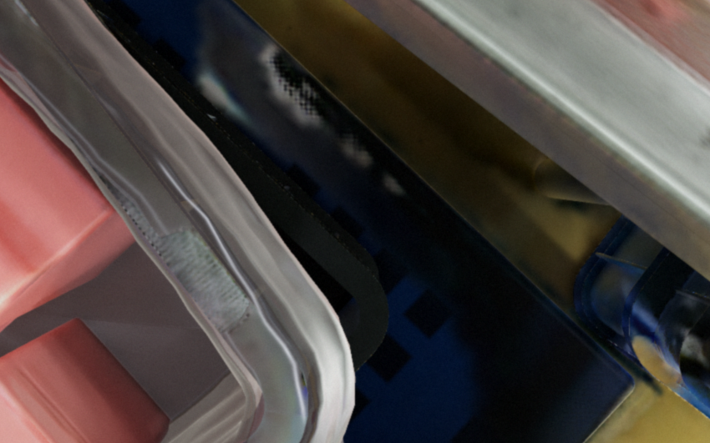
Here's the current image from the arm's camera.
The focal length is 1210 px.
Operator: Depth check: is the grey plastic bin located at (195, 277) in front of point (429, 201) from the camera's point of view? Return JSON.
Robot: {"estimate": true}
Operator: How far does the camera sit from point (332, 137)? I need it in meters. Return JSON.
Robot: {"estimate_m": 0.988}
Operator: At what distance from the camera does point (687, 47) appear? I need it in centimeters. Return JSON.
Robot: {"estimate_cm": 30.5}
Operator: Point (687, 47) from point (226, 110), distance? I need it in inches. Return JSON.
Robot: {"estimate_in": 27.9}
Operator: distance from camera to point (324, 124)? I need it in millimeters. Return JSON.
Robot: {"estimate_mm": 987}
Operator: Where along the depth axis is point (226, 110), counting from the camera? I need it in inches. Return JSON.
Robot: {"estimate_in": 38.8}
